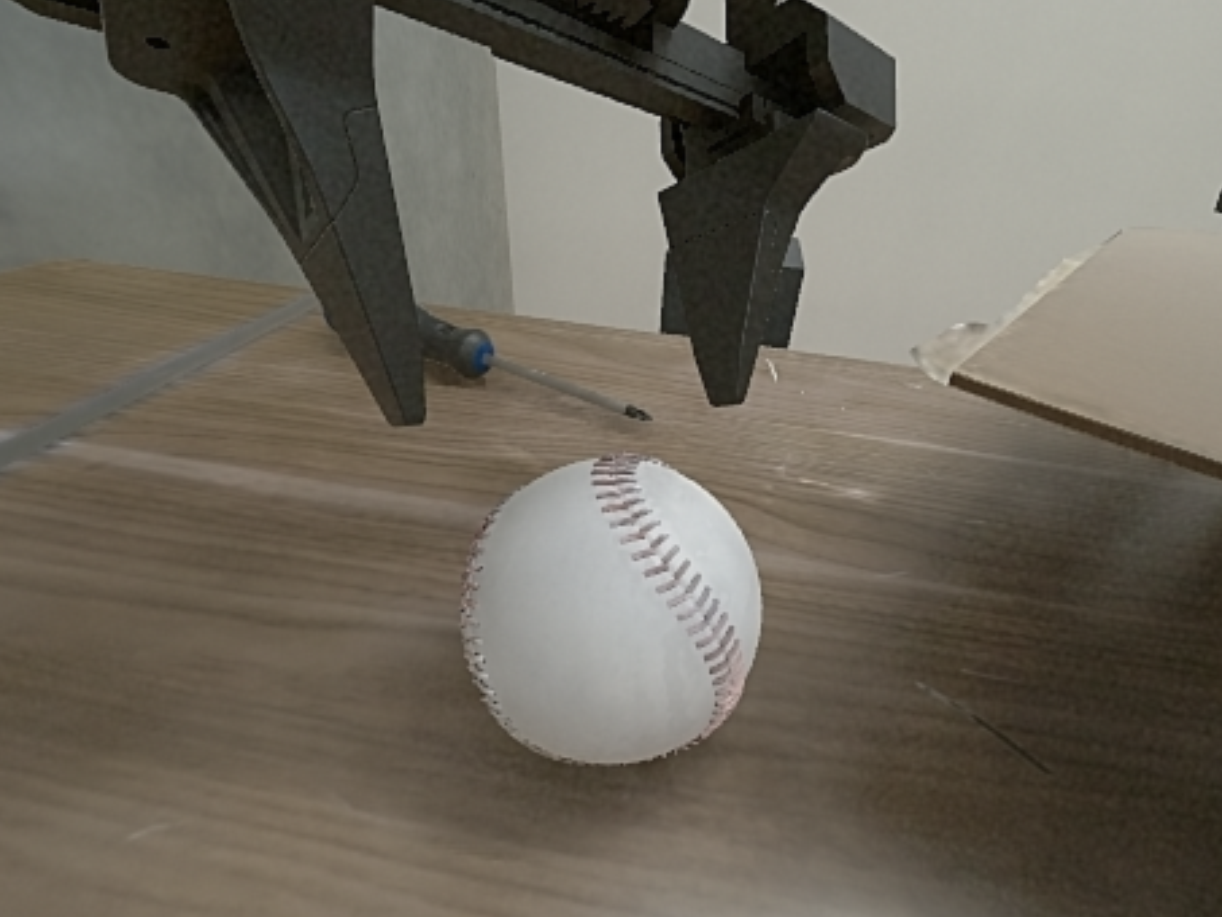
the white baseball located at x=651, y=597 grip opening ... 6.4cm.
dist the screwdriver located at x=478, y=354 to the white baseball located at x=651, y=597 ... 23.8cm.
